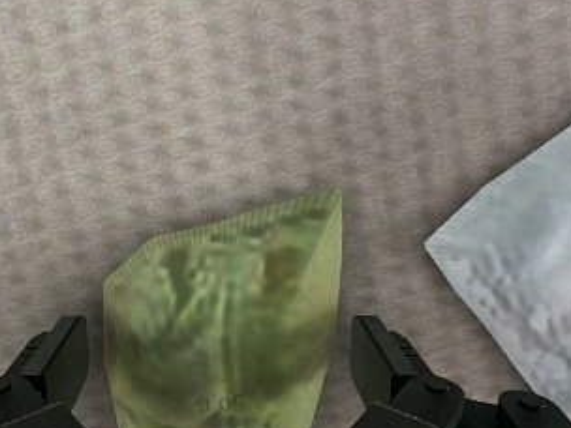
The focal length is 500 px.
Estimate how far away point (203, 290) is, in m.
0.15
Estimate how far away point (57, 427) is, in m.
0.09
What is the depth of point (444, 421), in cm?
10.3
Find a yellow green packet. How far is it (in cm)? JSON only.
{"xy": [188, 320], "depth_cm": 14.3}
